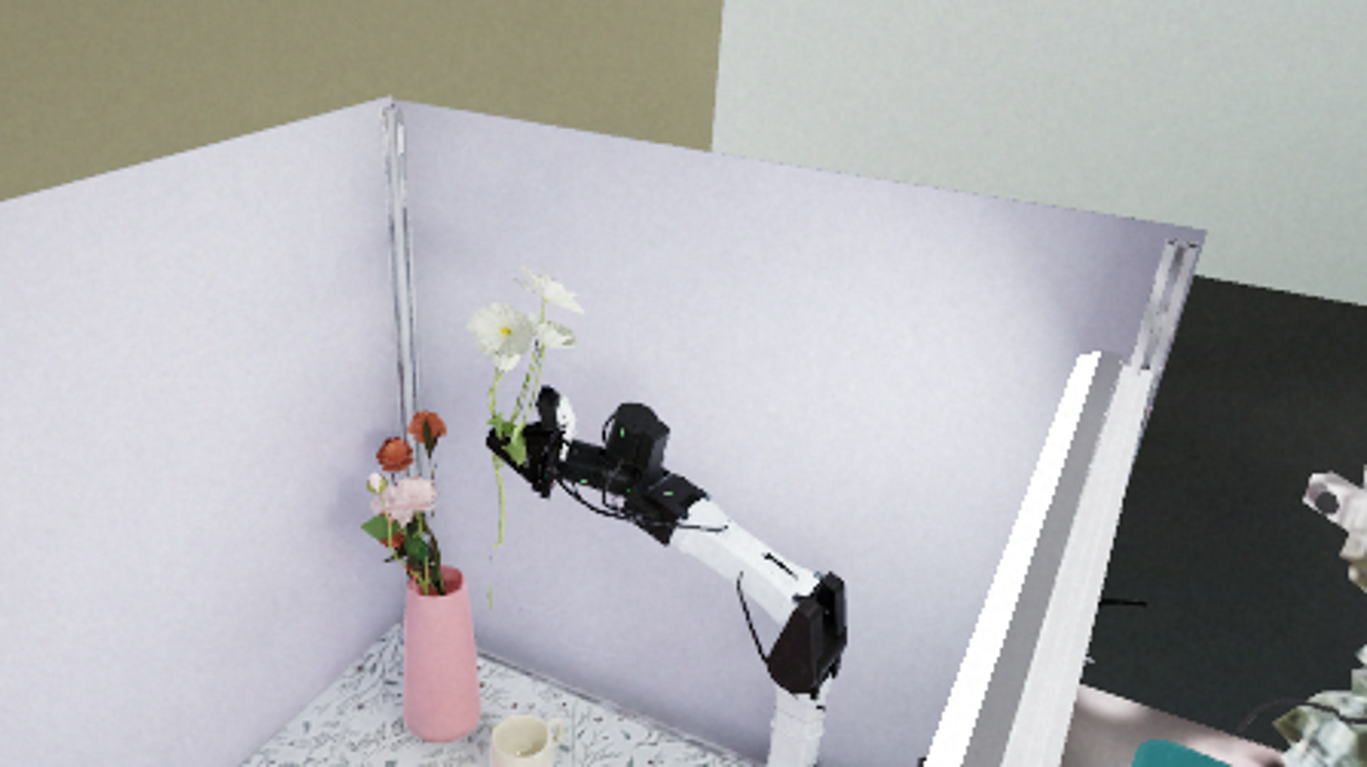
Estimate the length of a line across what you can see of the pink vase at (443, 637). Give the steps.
Actual span ~ 28.0 cm
Opposite edges: (443, 565), (443, 741)
Span in the image = 741 - 565 = 176 px
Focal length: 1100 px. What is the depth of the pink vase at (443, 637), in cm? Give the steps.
Distance from the camera = focal length * actual span / span in the image = 1100 * 28.0 / 176 = 175.0 cm
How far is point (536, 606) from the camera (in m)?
1.893
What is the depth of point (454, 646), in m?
1.658
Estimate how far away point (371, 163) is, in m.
1.600
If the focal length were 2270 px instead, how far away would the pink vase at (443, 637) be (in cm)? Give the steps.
Distance from the camera = focal length * actual span / span in the image = 2270 * 28.0 / 176 = 361.1 cm
